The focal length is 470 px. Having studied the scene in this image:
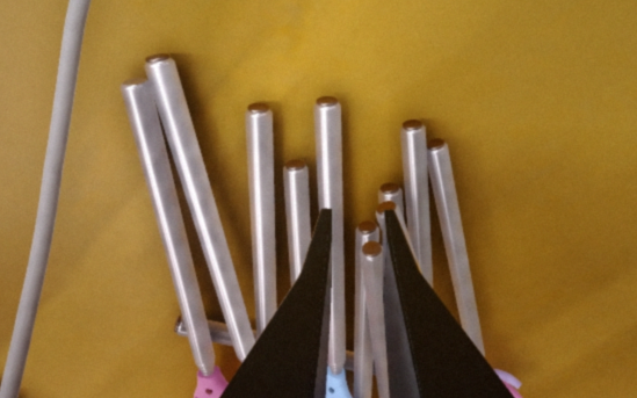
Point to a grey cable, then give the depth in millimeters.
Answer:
(66, 63), 114 millimeters

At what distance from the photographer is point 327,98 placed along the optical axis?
0.161 metres

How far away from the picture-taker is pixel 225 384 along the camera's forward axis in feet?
0.751

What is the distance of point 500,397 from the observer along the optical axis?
0.288ft

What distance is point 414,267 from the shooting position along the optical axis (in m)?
0.117

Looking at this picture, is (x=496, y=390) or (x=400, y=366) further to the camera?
(x=400, y=366)

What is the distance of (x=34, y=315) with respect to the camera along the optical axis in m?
0.122

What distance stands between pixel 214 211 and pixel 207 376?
0.307ft

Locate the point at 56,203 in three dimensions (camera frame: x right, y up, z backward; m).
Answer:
(-0.066, -0.001, -0.123)

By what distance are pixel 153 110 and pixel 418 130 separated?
0.090m

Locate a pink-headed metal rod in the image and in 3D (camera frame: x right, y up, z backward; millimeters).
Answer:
(154, 150), at (-54, 16, -159)

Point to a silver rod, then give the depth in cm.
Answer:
(420, 225), 18.9 cm

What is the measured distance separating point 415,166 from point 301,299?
0.083 m

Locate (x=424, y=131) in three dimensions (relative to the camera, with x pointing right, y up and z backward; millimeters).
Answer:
(38, 24, -168)

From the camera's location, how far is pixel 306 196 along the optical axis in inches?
7.04

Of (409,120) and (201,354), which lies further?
(201,354)

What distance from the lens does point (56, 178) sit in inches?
4.76

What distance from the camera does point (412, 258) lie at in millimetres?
120

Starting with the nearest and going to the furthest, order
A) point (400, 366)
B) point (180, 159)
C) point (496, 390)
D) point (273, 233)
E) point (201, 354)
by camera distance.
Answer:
1. point (496, 390)
2. point (400, 366)
3. point (180, 159)
4. point (273, 233)
5. point (201, 354)
